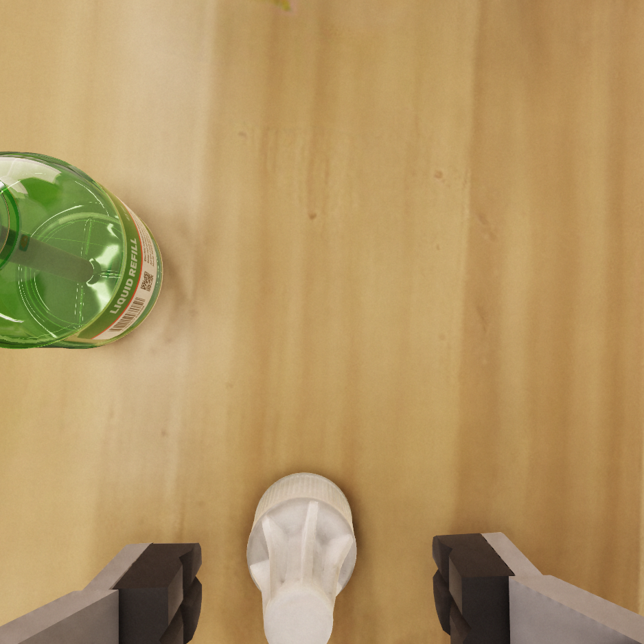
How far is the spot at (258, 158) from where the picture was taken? Around 4.6 inches
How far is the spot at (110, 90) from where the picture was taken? Around 4.6 inches
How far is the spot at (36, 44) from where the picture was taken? Around 4.7 inches
